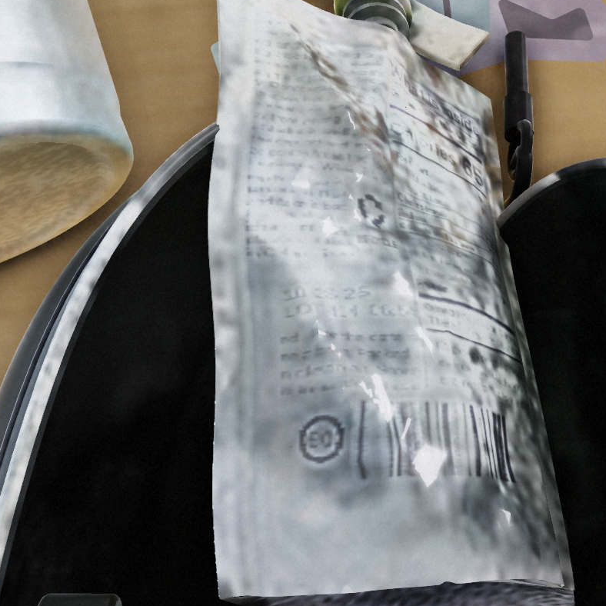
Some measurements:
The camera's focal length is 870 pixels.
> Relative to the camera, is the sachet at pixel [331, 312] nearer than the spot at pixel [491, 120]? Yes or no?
Yes.
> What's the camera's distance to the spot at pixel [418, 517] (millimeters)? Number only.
116
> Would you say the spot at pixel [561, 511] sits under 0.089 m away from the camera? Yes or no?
No.
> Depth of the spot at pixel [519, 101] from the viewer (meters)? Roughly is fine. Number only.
0.18
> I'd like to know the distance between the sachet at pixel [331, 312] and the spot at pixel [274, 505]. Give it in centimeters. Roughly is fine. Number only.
3
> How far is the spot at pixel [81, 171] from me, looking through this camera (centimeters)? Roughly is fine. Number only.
15
